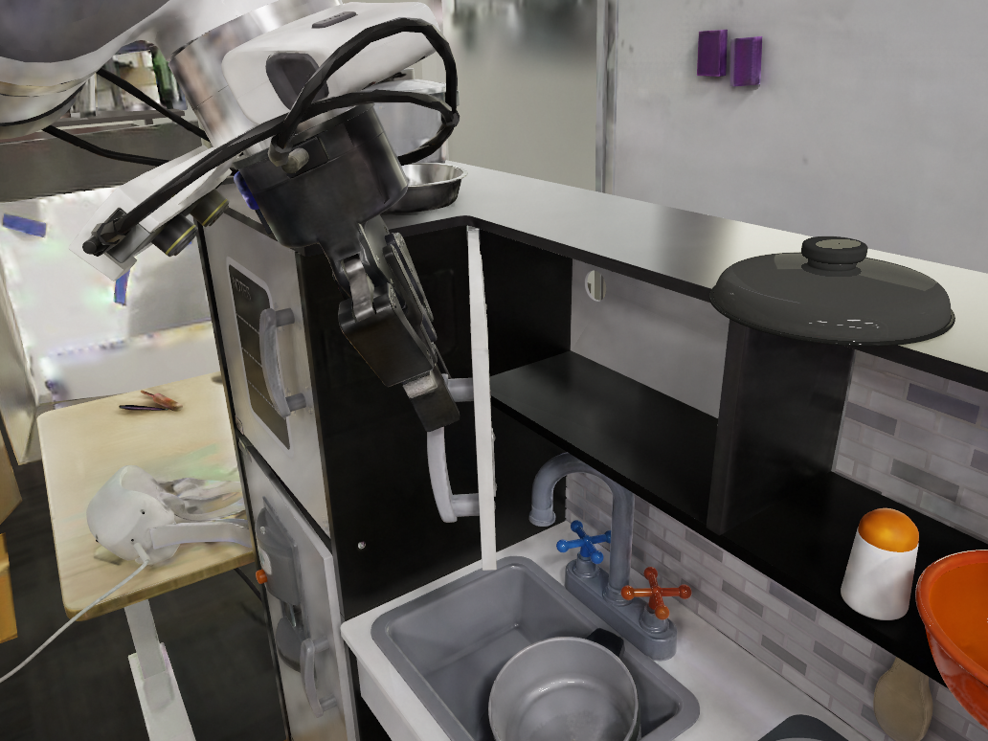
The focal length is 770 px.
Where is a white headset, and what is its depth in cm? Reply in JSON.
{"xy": [132, 507], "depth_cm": 103.7}
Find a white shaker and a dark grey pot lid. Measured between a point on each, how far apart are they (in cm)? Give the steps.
White shaker: at (875, 581), depth ≈ 41.5 cm
Dark grey pot lid: at (869, 308), depth ≈ 36.8 cm
Difference across the image ≈ 14.7 cm
Depth difference = 41.5 − 36.8 = 4.7 cm
Distance = √(difference across the image² + depth difference²) = √(14.7² + 4.7²) = 15.4 cm
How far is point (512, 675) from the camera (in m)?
0.684
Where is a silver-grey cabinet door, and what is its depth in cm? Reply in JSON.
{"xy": [311, 717], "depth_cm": 95.2}
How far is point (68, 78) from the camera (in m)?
0.310
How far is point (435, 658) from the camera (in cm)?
76.4
